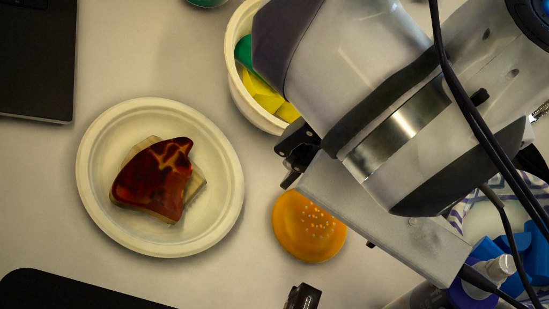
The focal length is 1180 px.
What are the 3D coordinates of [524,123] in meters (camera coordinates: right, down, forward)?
(0.162, -0.020, 0.766)

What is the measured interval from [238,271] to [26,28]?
0.285m

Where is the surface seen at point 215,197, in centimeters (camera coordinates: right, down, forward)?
(-5.3, 3.8, 105.3)

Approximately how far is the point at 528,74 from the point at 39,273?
0.354 metres

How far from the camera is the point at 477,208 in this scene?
45.67 inches

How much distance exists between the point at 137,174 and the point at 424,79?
0.364 metres

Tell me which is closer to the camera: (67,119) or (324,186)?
(324,186)

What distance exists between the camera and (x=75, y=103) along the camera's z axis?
3.424 feet

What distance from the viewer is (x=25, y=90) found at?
39.98 inches

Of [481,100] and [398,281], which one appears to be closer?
[481,100]

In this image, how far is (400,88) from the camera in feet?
2.349

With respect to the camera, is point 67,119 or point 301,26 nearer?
point 301,26

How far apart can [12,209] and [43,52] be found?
14.8 cm

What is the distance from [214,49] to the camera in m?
1.125

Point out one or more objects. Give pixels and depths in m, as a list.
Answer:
- toy steak [148, 176]: 1.018 m

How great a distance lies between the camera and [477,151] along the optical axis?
0.724 m

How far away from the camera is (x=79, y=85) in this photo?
105.3 centimetres

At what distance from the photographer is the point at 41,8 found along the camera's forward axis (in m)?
1.055
